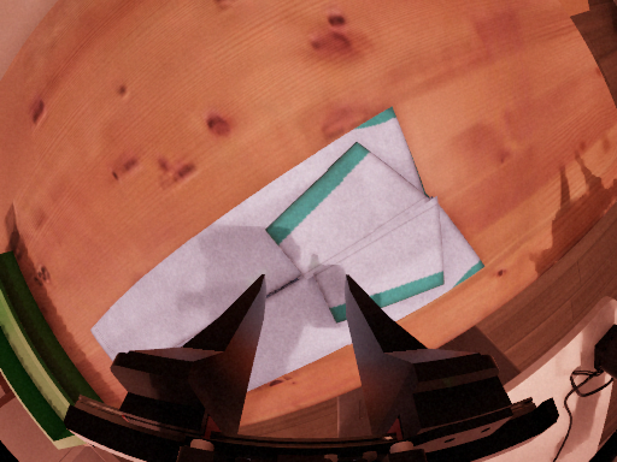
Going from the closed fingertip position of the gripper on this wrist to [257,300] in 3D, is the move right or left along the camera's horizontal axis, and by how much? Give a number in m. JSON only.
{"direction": "left", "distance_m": 0.021}

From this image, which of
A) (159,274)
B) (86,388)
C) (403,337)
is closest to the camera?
(403,337)

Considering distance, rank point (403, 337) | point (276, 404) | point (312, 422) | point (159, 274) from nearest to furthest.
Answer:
point (403, 337) → point (159, 274) → point (276, 404) → point (312, 422)

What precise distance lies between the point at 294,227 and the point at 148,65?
0.241 metres

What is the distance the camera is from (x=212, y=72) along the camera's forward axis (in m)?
0.230

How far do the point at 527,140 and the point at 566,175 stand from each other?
0.241 ft

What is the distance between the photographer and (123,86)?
0.777ft

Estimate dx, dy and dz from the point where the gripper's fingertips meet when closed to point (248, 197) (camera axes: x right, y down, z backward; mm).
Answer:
(-50, -57, -97)

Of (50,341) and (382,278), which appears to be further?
(50,341)

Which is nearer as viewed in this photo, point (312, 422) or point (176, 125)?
point (176, 125)

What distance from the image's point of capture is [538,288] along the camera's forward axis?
3.145ft

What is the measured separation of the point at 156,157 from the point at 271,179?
12.5cm

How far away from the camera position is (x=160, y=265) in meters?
0.253

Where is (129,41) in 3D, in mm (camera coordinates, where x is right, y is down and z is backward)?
(-212, -225, -228)

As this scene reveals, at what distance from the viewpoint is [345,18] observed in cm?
21.3

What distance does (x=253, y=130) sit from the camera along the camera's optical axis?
0.236 m

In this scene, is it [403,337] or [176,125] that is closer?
[403,337]

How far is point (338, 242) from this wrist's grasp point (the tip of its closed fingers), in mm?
97

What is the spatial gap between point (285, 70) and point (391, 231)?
6.82 inches

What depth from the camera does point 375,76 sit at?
0.725 feet

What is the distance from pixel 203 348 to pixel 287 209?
157 millimetres

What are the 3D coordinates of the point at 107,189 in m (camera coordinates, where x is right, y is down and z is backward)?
(-0.225, -0.047, -0.255)

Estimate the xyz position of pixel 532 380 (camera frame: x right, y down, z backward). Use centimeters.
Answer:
(27.8, 18.6, -23.2)

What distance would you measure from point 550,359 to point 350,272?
0.293m

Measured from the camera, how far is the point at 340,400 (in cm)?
62.3

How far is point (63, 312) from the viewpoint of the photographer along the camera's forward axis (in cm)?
28.9

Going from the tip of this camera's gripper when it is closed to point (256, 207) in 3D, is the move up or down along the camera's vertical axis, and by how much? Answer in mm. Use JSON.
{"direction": "up", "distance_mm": 49}
